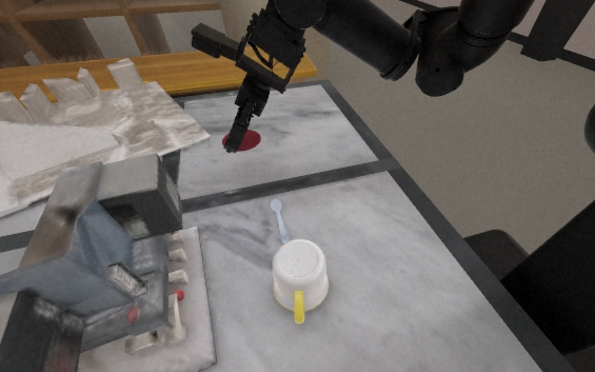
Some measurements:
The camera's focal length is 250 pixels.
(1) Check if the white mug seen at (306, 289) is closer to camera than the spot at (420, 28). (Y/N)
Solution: Y
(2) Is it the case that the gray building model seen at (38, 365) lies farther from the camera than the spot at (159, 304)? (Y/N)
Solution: N
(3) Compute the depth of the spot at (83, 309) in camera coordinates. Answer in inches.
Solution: around 13.0 in
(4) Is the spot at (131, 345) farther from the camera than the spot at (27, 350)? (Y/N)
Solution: Y
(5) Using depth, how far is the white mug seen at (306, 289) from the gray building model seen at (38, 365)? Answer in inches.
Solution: around 11.7 in
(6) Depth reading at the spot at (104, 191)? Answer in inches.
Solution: around 14.2 in
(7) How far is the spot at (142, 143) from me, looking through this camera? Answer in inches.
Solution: around 31.3 in
